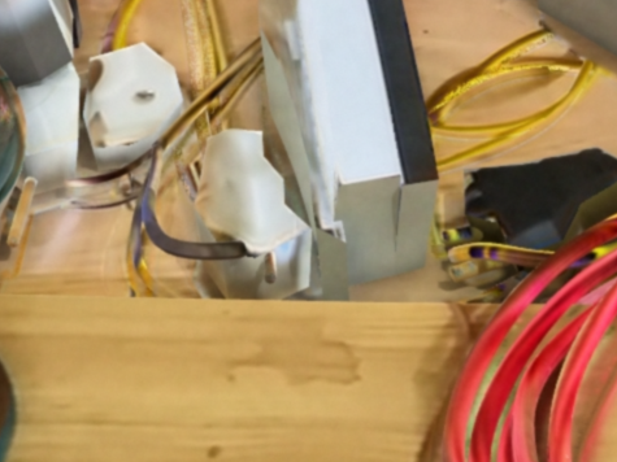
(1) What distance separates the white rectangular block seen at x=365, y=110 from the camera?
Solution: 996 millimeters
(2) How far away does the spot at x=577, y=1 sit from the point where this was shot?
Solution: 1068 millimeters
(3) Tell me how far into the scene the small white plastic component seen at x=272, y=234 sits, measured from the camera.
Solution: 992 millimeters
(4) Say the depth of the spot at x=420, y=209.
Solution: 985 millimeters
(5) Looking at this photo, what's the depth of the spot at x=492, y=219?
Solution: 1001 millimeters
